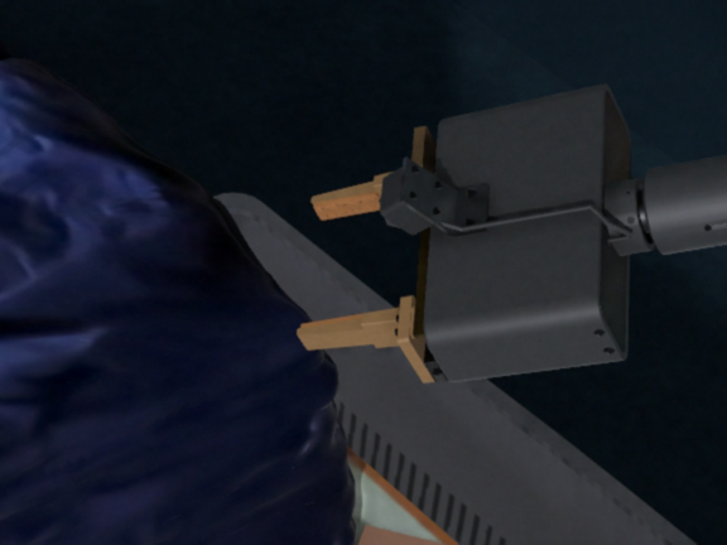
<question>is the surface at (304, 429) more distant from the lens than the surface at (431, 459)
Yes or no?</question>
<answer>no</answer>
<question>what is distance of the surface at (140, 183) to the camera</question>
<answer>around 1.49 m</answer>
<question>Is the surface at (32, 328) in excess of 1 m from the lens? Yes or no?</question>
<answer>yes</answer>
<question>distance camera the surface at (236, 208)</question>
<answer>around 2.44 m</answer>
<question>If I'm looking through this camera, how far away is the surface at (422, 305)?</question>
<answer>around 1.30 m</answer>
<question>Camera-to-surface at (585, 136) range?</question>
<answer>around 1.31 m</answer>
